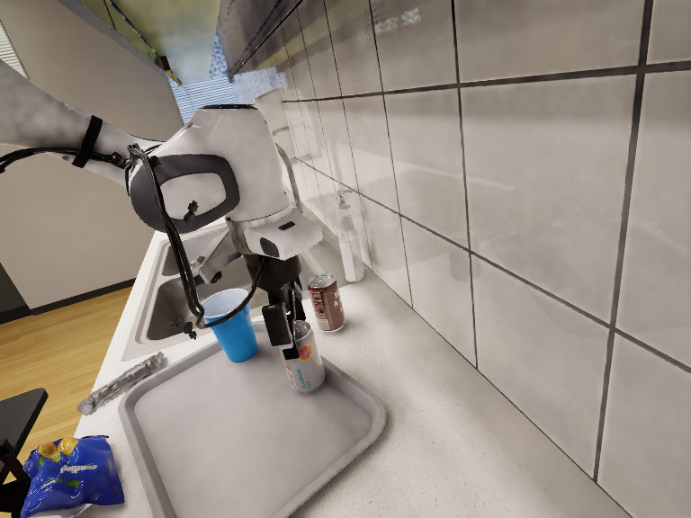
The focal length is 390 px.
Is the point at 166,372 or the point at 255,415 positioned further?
the point at 166,372

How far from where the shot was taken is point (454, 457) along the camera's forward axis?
0.474 meters

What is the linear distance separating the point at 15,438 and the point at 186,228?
56.5 centimetres

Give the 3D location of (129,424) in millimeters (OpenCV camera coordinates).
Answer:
(-340, 259, 610)

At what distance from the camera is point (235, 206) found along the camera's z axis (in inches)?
17.88

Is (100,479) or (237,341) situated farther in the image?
(237,341)

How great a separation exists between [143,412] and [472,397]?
1.750 feet

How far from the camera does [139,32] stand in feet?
3.005

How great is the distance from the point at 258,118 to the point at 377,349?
43.0 cm

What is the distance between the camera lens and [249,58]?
1.786m

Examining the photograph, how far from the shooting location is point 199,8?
0.801 metres

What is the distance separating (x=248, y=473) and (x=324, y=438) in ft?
0.348

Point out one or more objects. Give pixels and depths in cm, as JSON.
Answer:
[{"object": "foil-wrapped bar", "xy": [120, 384], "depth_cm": 71.8}, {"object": "clear soap pump bottle", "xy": [351, 253], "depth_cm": 87.1}, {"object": "blue snack bag", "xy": [82, 477], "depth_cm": 49.7}, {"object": "reddish-brown soda can", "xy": [334, 321], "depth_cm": 74.4}]

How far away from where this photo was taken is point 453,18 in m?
0.402

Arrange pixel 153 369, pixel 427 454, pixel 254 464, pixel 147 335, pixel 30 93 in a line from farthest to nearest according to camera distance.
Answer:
pixel 147 335
pixel 153 369
pixel 254 464
pixel 427 454
pixel 30 93

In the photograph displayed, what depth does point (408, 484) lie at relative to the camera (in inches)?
17.90

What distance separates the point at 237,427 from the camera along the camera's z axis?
0.581 m

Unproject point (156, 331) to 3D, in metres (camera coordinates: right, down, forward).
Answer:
(-0.472, 0.180, 0.967)
